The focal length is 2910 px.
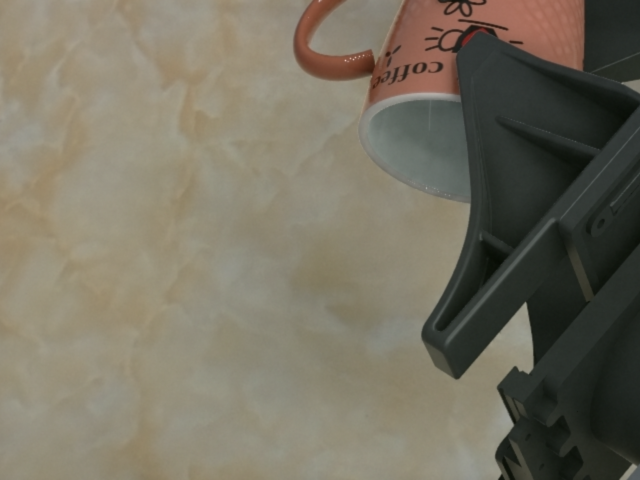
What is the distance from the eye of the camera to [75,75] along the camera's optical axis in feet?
4.039

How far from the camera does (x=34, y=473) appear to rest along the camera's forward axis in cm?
117.5

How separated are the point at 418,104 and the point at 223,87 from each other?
261mm

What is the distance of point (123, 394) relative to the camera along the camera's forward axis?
1.183m

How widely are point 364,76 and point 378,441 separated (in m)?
0.251

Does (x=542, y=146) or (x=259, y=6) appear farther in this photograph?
(x=259, y=6)

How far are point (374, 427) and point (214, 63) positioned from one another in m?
0.174

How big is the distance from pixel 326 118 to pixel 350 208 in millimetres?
41

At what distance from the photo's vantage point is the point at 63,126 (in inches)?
48.18

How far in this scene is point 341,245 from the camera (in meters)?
1.198

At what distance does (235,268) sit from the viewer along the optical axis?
1.198m

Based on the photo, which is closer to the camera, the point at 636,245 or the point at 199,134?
the point at 636,245

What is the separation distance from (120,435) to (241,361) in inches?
2.27

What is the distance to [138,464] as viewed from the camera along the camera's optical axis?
3.849 feet

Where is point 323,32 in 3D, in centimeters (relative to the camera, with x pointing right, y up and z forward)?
(0.1, 8.8, 123.0)

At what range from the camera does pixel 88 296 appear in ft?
3.931

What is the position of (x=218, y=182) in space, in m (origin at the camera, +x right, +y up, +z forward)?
(-0.042, 0.024, 1.211)

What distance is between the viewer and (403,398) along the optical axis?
117.5 cm

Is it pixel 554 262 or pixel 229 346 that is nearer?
pixel 554 262

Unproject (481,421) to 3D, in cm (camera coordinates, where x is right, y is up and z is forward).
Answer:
(6.5, -7.3, 117.0)

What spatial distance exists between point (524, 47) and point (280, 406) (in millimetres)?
298
